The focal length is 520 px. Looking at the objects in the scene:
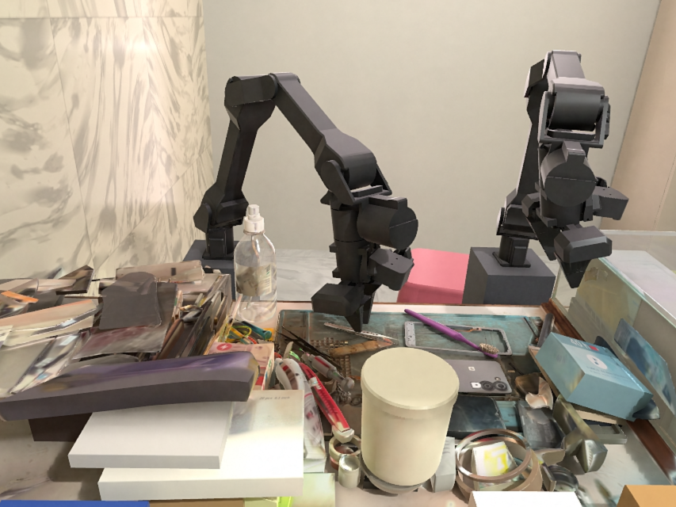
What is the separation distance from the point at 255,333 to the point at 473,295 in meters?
0.544

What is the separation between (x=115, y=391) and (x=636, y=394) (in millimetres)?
599

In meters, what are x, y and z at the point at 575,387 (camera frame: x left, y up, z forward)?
(-0.286, -0.162, 0.621)

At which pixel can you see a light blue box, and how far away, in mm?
(586, 369), 624 mm

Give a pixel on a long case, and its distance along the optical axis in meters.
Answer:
(177, 386), 0.532 meters

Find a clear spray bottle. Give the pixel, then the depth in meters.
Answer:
(255, 266), 0.803 meters

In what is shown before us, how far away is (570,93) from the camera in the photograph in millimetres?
645

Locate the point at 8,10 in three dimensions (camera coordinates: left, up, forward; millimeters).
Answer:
(604, 445, 948)

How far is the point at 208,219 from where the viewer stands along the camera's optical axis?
3.285ft

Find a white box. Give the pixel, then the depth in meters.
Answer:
(258, 458), 0.502 meters

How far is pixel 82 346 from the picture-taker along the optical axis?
629 mm

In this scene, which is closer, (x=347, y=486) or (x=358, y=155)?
(x=347, y=486)

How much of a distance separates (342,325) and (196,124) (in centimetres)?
179.4

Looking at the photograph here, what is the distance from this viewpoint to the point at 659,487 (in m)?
0.450

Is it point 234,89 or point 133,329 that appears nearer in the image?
point 133,329

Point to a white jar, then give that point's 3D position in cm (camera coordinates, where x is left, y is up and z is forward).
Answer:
(418, 405), at (-7.5, -14.1, 47.8)

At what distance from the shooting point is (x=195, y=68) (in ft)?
7.626

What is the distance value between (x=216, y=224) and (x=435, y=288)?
888 mm

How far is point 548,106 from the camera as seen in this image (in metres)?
0.659

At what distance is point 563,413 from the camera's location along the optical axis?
2.068 ft

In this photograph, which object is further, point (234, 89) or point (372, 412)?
point (234, 89)

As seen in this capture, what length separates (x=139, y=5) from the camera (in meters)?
1.614
